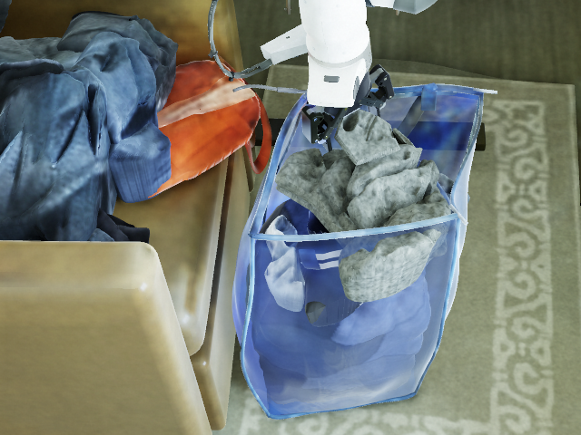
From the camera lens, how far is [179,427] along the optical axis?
1.599 m

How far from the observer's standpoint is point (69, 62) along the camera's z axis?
155.7cm

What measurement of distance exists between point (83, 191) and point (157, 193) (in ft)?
0.682

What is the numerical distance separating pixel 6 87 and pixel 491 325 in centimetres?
106.4

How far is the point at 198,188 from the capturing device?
168.2 cm

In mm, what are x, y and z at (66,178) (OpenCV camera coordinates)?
(-332, -57, 1448)

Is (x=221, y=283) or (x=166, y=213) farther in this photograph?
(x=221, y=283)

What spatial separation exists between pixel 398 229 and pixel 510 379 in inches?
25.85

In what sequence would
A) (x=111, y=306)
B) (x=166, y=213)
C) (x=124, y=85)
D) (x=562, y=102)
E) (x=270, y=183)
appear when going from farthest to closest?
(x=562, y=102), (x=166, y=213), (x=124, y=85), (x=270, y=183), (x=111, y=306)

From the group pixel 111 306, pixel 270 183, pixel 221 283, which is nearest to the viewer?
pixel 111 306

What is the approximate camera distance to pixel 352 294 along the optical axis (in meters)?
1.431

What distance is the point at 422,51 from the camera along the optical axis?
2.486m

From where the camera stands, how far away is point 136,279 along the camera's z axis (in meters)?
1.285

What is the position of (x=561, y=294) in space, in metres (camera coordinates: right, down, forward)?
(0.562, 0.161, 2.022)

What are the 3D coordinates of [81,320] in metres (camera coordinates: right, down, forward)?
(-0.288, 0.142, 1.341)

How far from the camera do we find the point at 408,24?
2548 millimetres

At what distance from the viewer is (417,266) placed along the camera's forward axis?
1425mm

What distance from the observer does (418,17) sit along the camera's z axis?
2.563 meters

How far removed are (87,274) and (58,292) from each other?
4.6 centimetres

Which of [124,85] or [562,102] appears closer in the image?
[124,85]

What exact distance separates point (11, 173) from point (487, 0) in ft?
5.156

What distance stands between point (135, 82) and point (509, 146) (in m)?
1.041

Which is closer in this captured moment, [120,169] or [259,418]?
[120,169]
